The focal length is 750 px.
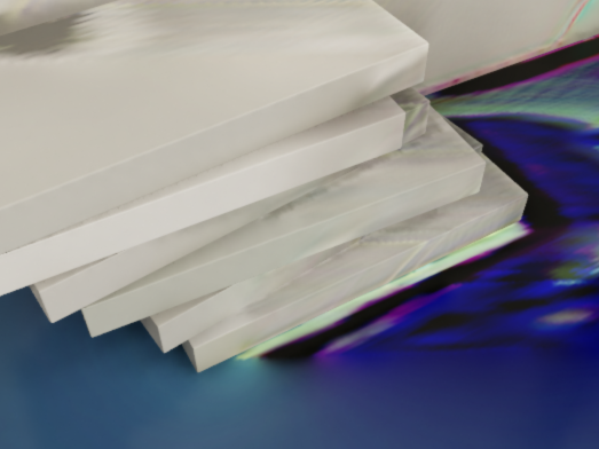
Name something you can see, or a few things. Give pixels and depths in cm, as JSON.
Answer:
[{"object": "flat white box", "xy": [434, 236], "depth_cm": 29.3}]

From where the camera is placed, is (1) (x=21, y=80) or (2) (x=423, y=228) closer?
(1) (x=21, y=80)

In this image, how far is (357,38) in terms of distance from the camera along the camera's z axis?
24.5cm

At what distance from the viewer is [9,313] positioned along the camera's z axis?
0.289 m

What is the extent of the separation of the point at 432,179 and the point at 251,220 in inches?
2.67

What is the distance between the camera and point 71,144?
209 millimetres

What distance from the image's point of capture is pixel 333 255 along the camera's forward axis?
28.6 centimetres

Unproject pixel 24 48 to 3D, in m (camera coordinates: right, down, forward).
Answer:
(-0.089, -0.057, 0.241)

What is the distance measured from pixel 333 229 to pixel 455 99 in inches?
5.97

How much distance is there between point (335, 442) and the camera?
0.252 meters

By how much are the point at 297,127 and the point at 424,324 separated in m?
0.098

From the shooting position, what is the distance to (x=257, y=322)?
26.7cm

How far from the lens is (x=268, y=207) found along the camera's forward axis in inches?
10.03

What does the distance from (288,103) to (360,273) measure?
0.083 m

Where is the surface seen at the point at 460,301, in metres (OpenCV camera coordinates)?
(0.063, 0.030, 0.292)

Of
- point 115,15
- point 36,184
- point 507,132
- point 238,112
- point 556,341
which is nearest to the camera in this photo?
point 36,184

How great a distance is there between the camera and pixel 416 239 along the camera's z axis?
292 mm

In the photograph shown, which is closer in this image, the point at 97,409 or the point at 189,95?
the point at 189,95
